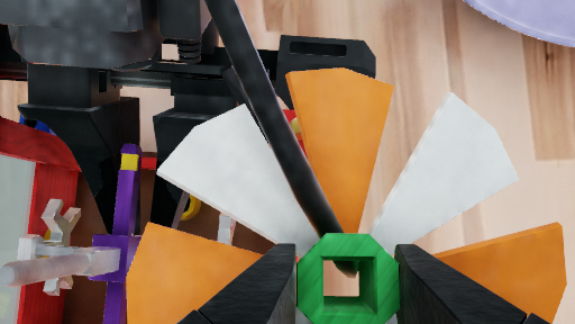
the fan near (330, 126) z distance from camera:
11.8 cm
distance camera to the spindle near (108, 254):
19.3 cm
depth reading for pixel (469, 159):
11.8 cm
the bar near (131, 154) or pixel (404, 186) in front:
pixel (404, 186)
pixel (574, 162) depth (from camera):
33.0 cm
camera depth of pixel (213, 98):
21.9 cm
